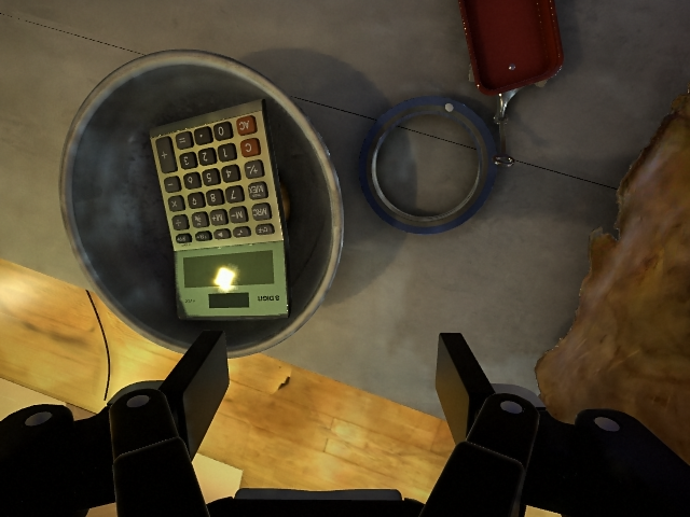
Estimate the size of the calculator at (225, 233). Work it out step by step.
Actual span ≈ 14.2 cm
Opposite edges: (207, 113), (239, 319)
Span in pixels = √((239 − 207)² + (319 − 113)²) = 208 px
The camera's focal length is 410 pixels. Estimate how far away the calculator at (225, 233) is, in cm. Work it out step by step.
Depth = focal length × actual span / span in pixels = 410 × 14.2 / 208 = 28.0 cm
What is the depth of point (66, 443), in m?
0.089
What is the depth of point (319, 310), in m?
0.357
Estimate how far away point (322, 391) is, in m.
1.269
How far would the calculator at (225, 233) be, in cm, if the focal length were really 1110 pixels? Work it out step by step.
Depth = focal length × actual span / span in pixels = 1110 × 14.2 / 208 = 75.8 cm
